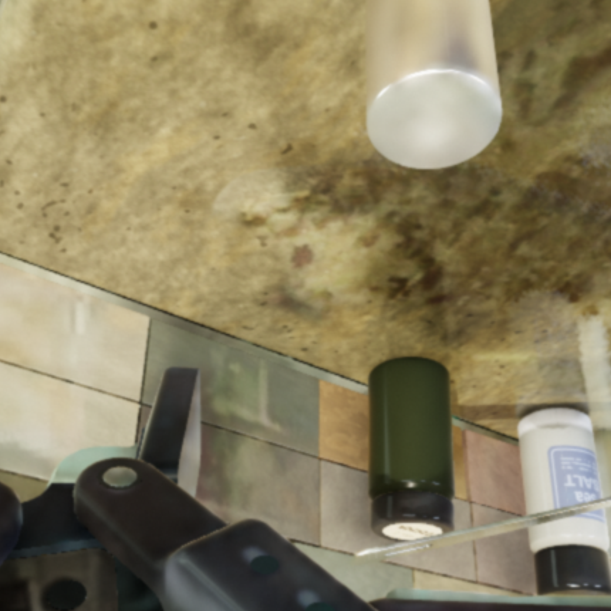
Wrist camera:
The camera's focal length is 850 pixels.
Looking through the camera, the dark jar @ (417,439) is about 16.6 in away.
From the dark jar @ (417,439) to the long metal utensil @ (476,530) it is 2.7 in.
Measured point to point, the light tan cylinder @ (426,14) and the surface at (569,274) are 8.4 in apart.
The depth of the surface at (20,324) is 14.9 in.
